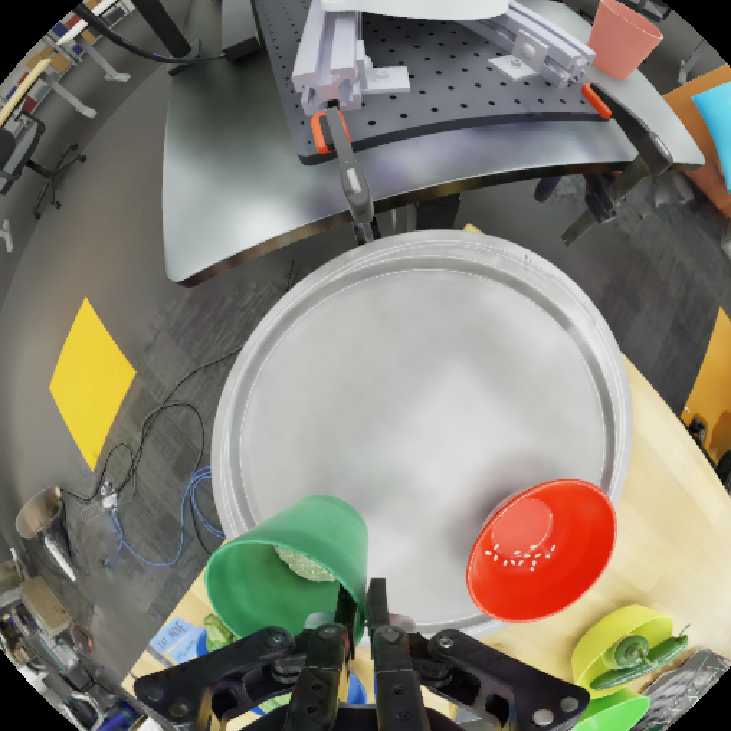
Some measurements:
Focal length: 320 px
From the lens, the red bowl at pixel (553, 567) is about 181 mm away.
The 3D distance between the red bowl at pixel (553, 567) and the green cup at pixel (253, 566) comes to 212 mm.
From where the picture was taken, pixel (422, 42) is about 195 mm away.
